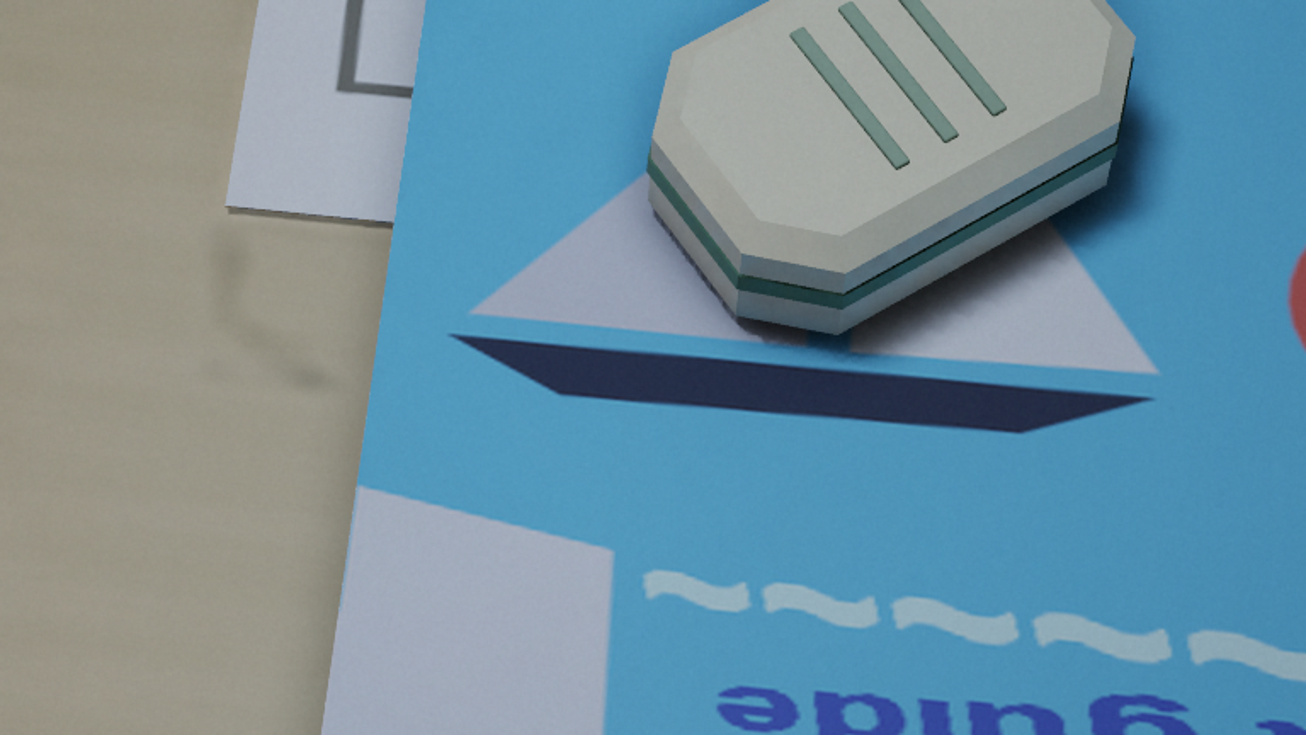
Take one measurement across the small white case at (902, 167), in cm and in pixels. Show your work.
Actual span ≈ 6.4 cm
Endpoints: (646, 167), (1110, 167)
Span in the image = 1110 − 646 = 464 px
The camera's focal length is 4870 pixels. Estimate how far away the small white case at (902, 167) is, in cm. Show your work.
Distance from the camera = focal length × actual span ÷ span in the image = 4870 × 6.4 ÷ 464 = 67.2 cm
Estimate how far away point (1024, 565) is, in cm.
65.0
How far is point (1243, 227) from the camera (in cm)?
67.8
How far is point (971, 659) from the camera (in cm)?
64.3
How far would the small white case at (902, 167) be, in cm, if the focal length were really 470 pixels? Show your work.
Distance from the camera = focal length × actual span ÷ span in the image = 470 × 6.4 ÷ 464 = 6.5 cm
